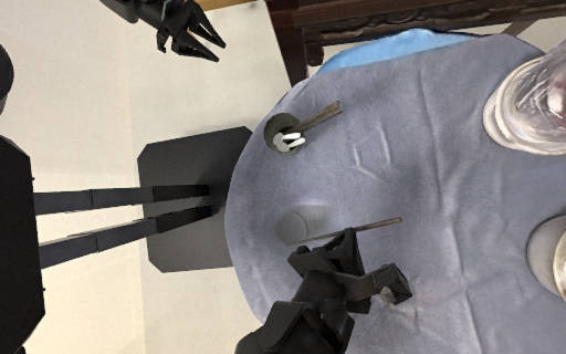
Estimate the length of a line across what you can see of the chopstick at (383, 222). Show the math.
Real span: about 7.5 cm
Opposite edges: (352, 229), (402, 219)
Apparent span = sqrt((402 - 352)^2 + (229 - 219)^2) = 51 px
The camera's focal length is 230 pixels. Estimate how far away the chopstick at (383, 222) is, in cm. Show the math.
Distance from the camera = focal length * real span / apparent span = 230 * 7.5 / 51 = 33.8 cm
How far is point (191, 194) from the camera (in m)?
0.89
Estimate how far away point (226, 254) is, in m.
1.01
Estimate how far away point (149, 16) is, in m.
0.39
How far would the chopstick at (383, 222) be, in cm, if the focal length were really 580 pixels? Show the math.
Distance from the camera = focal length * real span / apparent span = 580 * 7.5 / 51 = 85.3 cm
